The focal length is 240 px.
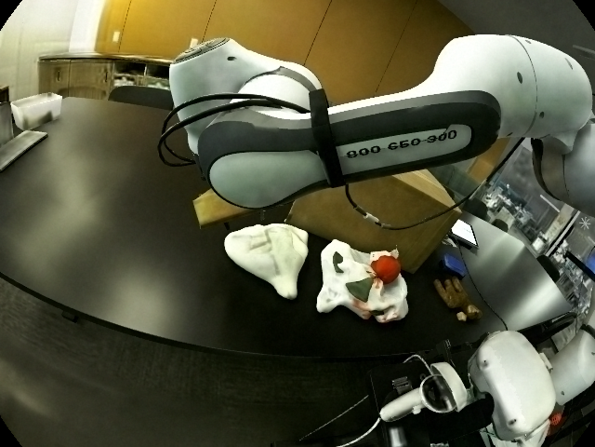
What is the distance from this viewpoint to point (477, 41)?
0.419ft

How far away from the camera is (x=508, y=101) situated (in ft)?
0.41

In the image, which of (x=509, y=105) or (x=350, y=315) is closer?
(x=509, y=105)

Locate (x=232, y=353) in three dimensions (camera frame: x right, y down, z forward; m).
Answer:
(-0.113, 0.227, 0.376)

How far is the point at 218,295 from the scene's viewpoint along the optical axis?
17.64 inches

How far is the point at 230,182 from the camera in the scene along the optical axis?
0.594ft

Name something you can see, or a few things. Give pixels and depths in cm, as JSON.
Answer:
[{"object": "white basket", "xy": [47, 109], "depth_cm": 60.7}, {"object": "white vr headset", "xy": [499, 374], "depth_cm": 19.5}, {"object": "crumpled cloth", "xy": [277, 249], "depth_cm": 51.8}, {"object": "closed laptop", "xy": [34, 139], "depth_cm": 51.4}, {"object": "white vr controller", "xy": [415, 399], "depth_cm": 26.2}]

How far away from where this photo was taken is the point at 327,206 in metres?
0.66

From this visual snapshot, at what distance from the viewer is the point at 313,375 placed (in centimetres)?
106.2

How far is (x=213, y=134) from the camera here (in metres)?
0.17

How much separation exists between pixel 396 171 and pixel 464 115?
0.07 m

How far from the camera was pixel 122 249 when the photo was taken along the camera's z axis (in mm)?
429

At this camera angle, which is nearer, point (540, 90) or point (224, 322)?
point (540, 90)

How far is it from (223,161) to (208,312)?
338 mm

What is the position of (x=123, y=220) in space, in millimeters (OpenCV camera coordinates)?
(-421, -8, 486)

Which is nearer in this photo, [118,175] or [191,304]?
[191,304]

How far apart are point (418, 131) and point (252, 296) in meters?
0.43

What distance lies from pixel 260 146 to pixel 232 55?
12.5 centimetres
